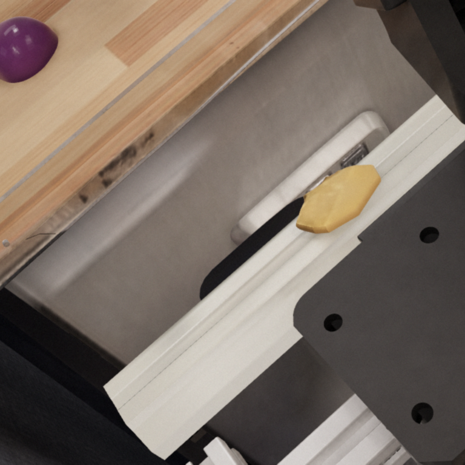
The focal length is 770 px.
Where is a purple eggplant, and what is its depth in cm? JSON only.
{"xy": [27, 43], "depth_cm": 42.8}
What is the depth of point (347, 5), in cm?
42.5
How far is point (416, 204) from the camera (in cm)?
24.5
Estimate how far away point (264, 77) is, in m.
0.420
